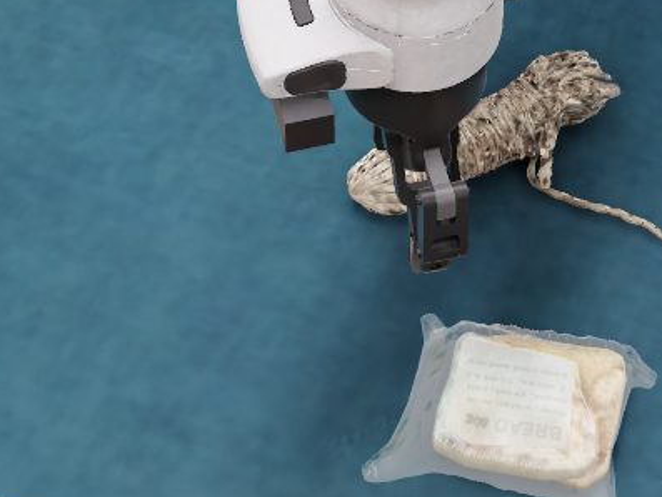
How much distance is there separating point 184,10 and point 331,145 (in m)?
0.143

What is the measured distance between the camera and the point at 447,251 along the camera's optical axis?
150.4cm

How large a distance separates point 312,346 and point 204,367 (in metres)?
0.066

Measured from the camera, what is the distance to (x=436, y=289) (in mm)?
1738

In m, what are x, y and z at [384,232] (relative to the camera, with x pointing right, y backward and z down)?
(0.033, -1.761, -0.010)

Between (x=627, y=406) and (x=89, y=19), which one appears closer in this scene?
(x=627, y=406)

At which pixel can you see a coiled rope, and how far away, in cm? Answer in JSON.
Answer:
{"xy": [501, 129], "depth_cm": 175.5}

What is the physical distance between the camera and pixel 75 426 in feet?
5.549

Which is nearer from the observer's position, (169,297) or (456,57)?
(456,57)

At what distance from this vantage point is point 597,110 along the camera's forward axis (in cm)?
178.0

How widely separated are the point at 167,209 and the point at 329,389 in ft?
0.535

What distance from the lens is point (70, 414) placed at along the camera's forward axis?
1.696 meters

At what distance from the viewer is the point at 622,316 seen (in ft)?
5.663

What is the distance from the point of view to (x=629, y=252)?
1.750m

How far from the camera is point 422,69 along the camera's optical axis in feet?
4.610

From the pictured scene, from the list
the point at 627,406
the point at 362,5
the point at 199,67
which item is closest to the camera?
the point at 362,5

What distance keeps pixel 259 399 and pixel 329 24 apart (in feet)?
1.174

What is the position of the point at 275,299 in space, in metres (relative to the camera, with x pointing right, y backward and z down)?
(-0.033, -1.737, 0.031)
